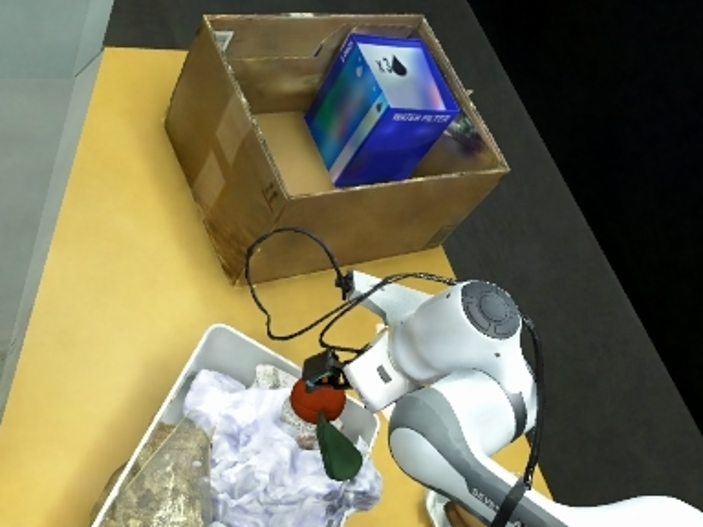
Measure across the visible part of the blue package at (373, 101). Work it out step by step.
Actual size ≈ 29.3 cm
Edge pixels: (344, 43), (409, 174)
Size in the image = √((409 - 344)² + (174 - 43)²) = 146 px
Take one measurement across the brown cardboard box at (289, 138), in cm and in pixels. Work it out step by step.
Actual size ≈ 54.5 cm
Edge pixels: (177, 161), (472, 102)
Size in the image = √((472 - 177)² + (161 - 102)²) = 301 px
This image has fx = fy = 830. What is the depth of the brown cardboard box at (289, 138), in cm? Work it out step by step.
Depth = focal length × actual size / size in the image = 830 × 54.5 / 301 = 150.3 cm
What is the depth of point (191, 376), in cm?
131.5
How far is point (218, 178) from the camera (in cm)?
139.2
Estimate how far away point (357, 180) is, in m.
1.636
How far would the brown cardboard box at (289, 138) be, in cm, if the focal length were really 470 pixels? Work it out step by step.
Depth = focal length × actual size / size in the image = 470 × 54.5 / 301 = 85.1 cm
